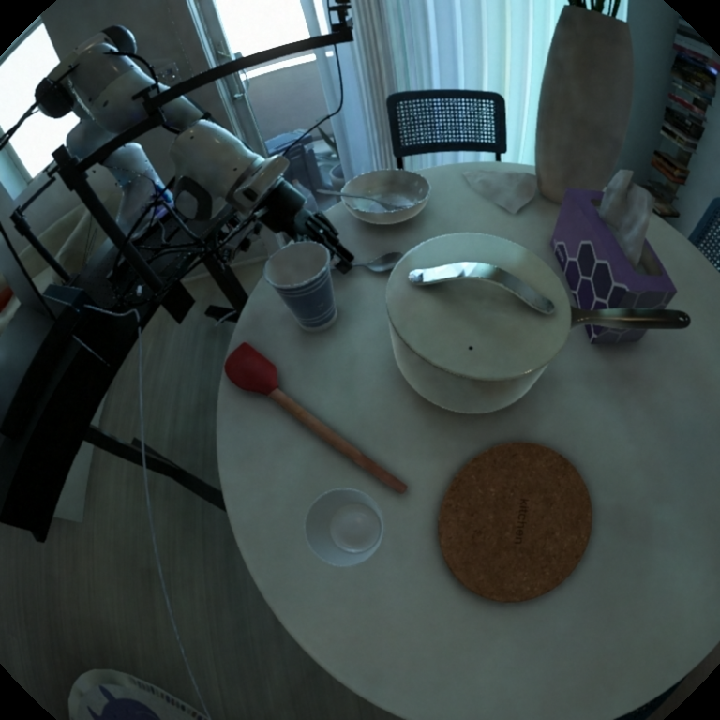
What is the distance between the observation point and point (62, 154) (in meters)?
0.288

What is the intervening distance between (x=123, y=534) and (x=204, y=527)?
493 mm

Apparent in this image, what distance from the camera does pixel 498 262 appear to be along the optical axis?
33.4 cm

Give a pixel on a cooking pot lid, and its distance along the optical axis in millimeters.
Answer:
(479, 277), 289 millimeters

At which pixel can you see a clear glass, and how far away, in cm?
[348, 515], 34.2 cm

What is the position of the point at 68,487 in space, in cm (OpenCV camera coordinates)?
(-162.6, 70.9, 119.3)

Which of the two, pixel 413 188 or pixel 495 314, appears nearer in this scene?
pixel 495 314

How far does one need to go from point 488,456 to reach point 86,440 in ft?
3.305

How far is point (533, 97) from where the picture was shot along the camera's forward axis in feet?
3.307

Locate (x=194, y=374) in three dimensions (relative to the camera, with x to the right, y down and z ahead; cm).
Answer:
(-81.2, 7.1, 145.1)

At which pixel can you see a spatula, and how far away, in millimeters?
[260, 370], 450 millimeters

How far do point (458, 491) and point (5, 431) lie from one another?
2.500 ft

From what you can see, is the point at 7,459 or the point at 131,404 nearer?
the point at 7,459

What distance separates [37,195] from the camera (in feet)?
2.237

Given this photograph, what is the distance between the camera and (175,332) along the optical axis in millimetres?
1629

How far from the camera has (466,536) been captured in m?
0.302

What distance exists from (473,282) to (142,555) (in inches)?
61.65

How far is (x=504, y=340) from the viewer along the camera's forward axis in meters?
0.284

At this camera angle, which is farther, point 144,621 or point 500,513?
point 144,621

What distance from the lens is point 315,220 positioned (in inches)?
18.99

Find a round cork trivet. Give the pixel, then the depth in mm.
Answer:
(497,533), 296 mm
